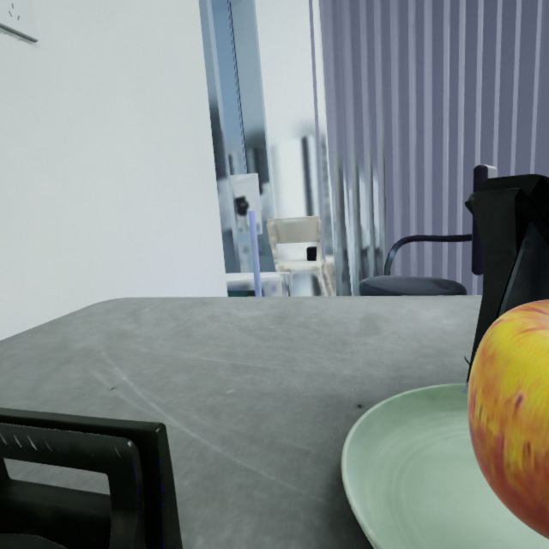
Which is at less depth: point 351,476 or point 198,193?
point 351,476
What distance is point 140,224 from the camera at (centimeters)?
92.9 cm
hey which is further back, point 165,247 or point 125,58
point 165,247
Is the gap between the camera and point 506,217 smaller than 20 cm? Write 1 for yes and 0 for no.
1
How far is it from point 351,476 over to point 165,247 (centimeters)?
90.3 cm
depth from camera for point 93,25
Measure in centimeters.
79.1 cm
